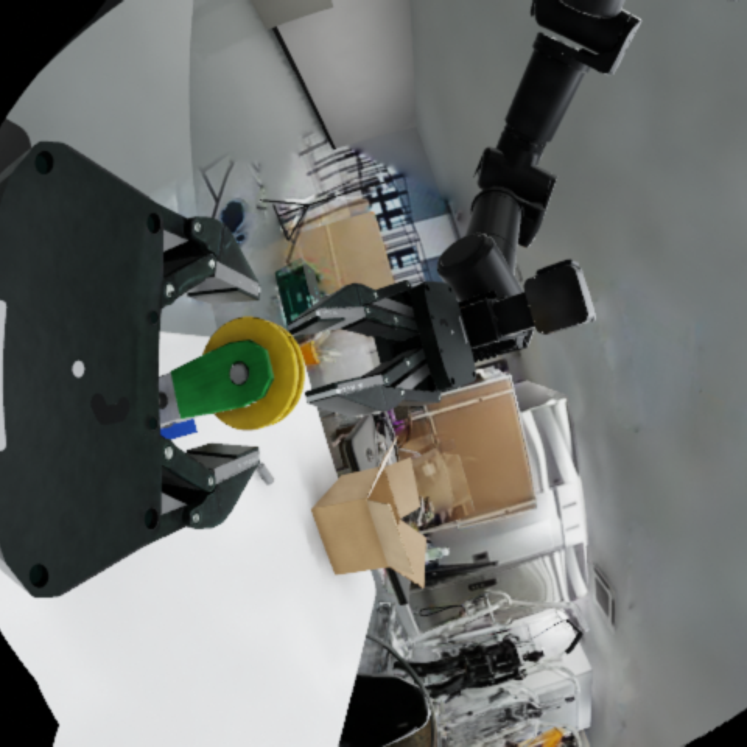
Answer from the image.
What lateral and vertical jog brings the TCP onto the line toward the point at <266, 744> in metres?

0.071 m to the left and 0.384 m down.

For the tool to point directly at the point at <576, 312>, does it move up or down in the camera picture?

Should be up.

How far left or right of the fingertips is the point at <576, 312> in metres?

0.190 m to the right.

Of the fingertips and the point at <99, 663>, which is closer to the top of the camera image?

The fingertips are nearer the top of the camera image than the point at <99, 663>.

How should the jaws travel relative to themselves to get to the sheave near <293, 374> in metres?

0.026 m to the right, 0.000 m down and 0.007 m forward to get there.

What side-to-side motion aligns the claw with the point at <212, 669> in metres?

Around 0.102 m to the left.

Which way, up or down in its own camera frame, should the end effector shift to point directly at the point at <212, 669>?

Should be down.

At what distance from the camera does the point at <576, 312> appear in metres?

Somewhere near 0.232 m.

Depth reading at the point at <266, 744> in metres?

It's 0.220 m away.

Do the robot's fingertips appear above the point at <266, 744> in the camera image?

Yes.

